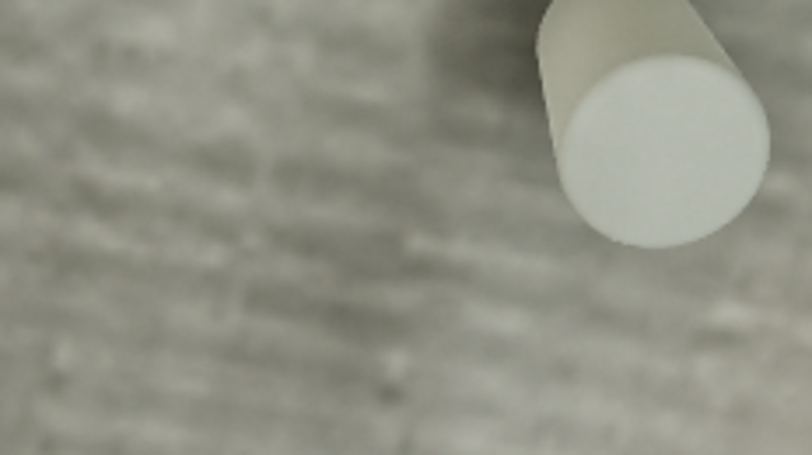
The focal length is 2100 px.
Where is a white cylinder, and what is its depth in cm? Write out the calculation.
Pixel: (617, 124)
Opposite edges: (556, 170), (722, 49)
Size in the image = √((722 − 556)² + (170 − 49)²) = 205 px
Physical size ≈ 1.8 cm
Distance from the camera = focal length × physical size ÷ size in the image = 2100 × 1.8 ÷ 205 = 18.4 cm
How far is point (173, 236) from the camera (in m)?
0.23
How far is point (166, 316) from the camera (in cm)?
23.1
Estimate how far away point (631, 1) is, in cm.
20.0
